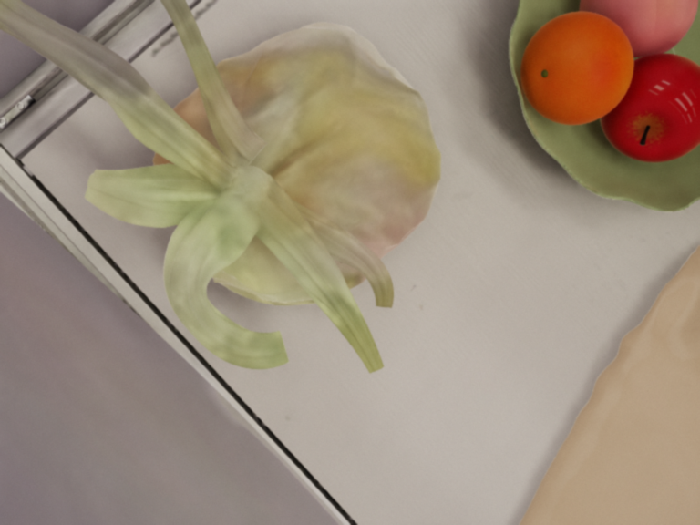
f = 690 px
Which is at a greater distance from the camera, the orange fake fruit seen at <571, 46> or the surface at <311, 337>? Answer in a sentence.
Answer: Seen from the camera, of the orange fake fruit seen at <571, 46> and the surface at <311, 337> the further one is the surface at <311, 337>.
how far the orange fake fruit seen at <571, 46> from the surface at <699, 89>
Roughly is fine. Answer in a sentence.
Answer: Taking depth into account, the orange fake fruit seen at <571, 46> and the surface at <699, 89> are 10 cm apart.
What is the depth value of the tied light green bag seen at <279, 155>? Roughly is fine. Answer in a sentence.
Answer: The tied light green bag seen at <279, 155> appears at a camera distance of 43 cm.
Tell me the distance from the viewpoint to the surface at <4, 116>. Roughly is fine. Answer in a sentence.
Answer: The photo places the surface at <4, 116> at a depth of 53 cm.
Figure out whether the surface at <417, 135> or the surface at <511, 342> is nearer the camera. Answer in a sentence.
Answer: Of the surface at <511, 342> and the surface at <417, 135>, the camera is closer to the surface at <417, 135>.
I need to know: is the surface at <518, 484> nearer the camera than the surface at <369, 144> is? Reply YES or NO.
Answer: NO
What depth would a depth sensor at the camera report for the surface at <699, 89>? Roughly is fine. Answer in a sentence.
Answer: The surface at <699, 89> sits 47 cm from the camera.
